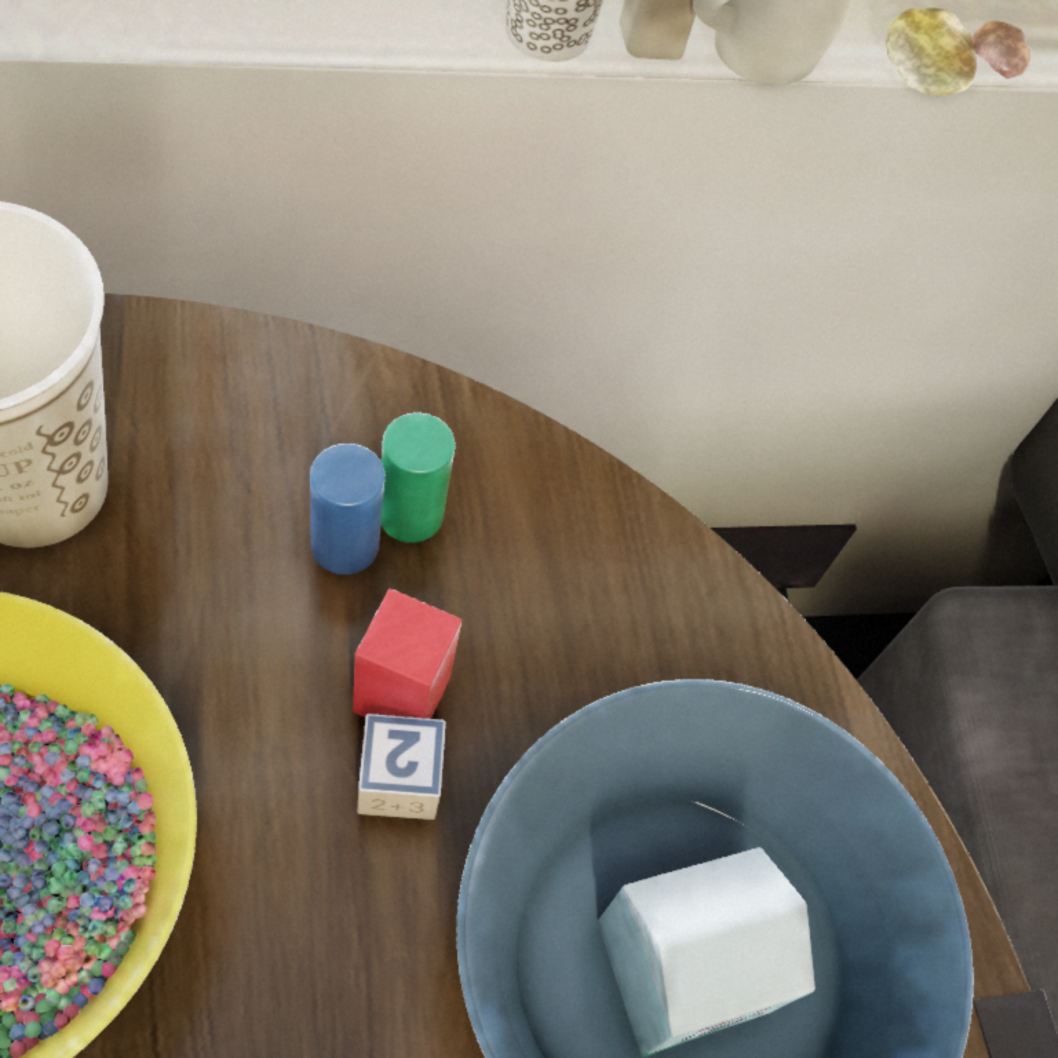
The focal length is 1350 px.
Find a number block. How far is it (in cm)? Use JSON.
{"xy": [405, 759], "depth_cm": 49.7}
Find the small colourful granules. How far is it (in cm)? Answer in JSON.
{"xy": [73, 729], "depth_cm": 48.6}
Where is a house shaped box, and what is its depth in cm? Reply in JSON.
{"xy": [674, 989], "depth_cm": 43.4}
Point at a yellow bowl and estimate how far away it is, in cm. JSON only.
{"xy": [81, 666], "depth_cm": 47.7}
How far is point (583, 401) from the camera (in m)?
1.366
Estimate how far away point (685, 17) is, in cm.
95.9
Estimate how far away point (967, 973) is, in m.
0.449
